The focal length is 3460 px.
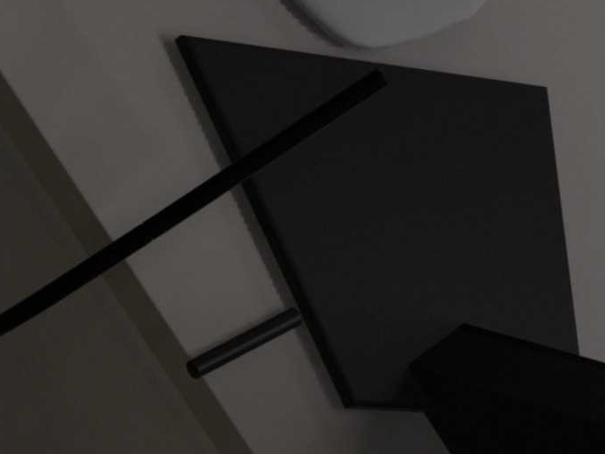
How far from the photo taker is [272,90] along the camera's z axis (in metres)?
1.416

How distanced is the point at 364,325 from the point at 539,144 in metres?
0.123

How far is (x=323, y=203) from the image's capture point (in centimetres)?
141.4

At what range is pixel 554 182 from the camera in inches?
57.81

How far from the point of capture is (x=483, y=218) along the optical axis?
1448mm

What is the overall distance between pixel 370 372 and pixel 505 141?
12.5 centimetres

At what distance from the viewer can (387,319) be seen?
4.641 feet

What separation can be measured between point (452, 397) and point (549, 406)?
5.9 centimetres

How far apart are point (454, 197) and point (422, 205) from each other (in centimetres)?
1.6

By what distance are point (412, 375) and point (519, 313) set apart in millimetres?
60

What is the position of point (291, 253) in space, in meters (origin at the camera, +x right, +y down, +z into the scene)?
(-0.005, 0.011, 1.401)

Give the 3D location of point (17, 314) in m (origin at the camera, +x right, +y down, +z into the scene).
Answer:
(-0.111, 0.034, 1.345)

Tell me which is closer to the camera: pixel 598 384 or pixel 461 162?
pixel 598 384

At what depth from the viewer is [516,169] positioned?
1461 mm

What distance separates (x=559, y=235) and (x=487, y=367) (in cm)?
9.4

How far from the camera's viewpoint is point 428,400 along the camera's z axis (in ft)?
4.639

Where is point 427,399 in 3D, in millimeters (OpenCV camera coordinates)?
(51, 71, 1414)

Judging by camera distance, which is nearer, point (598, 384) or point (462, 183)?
point (598, 384)

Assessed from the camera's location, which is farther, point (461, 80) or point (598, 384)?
point (461, 80)

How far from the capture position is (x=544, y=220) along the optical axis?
1461 mm

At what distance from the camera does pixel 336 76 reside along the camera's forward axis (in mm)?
1432
